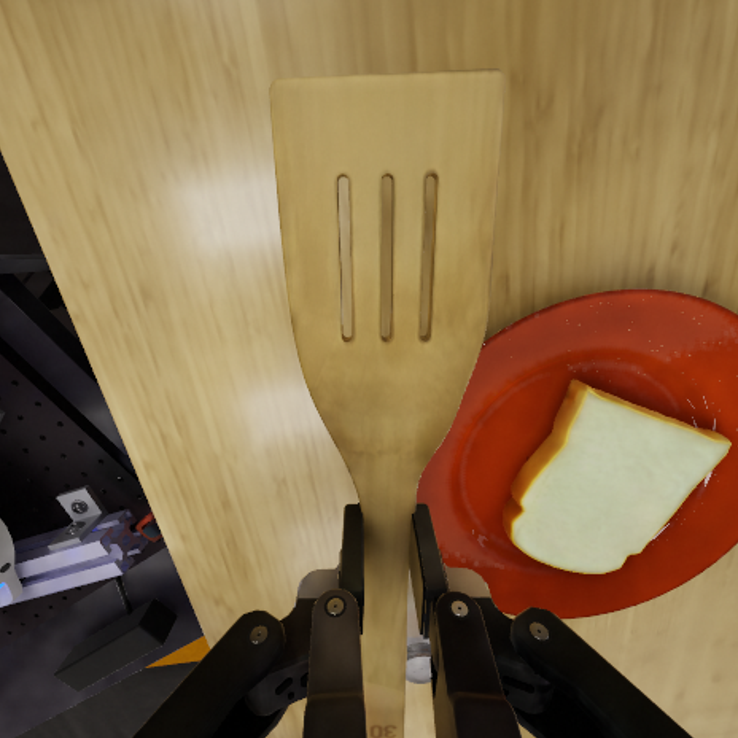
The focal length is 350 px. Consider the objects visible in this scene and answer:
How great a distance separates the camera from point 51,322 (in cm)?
32.6

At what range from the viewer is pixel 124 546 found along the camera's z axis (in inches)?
13.42

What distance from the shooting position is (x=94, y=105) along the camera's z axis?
18.7cm

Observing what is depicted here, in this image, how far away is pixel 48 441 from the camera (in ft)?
1.09

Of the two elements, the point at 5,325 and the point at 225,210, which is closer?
the point at 225,210

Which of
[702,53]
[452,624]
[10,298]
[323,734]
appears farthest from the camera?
[10,298]

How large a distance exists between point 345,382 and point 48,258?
22.0 cm

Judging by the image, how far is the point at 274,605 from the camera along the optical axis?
302 mm

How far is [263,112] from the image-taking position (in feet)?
0.62

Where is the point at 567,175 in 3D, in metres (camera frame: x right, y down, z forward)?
(0.110, -0.108, 0.203)

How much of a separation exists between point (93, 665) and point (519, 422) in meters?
0.56

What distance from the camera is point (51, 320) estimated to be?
1.073ft

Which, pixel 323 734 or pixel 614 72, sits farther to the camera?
pixel 614 72

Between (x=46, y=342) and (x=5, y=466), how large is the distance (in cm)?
14.1

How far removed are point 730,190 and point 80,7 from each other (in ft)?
1.17

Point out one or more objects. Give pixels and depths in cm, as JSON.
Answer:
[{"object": "wooden spatula", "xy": [455, 145], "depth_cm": 9.3}, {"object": "white bread slice", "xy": [571, 489], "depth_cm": 24.3}]

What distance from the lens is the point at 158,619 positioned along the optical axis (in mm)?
403

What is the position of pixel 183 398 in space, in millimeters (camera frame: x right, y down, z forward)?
(-128, 21, 239)
